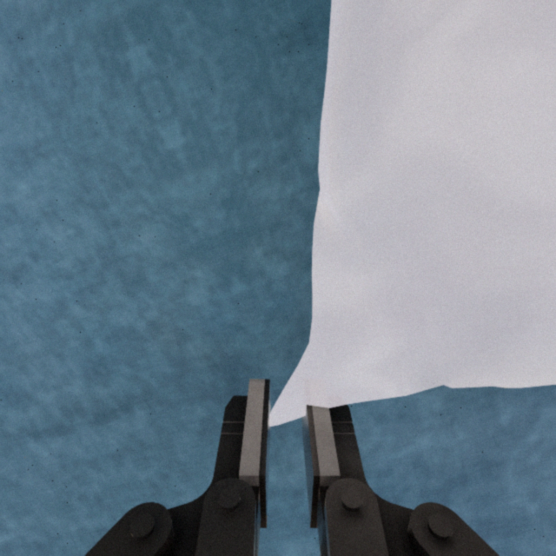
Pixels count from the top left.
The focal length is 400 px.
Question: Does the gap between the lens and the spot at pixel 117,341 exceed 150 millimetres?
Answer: yes

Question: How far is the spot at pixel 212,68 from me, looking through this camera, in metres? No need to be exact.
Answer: 0.15 metres

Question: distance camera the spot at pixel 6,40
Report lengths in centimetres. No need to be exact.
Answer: 15 centimetres

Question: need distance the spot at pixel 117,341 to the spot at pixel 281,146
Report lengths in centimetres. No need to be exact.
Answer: 12 centimetres

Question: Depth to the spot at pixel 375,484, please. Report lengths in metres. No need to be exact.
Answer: 0.22 metres

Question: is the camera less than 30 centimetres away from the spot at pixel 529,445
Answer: yes

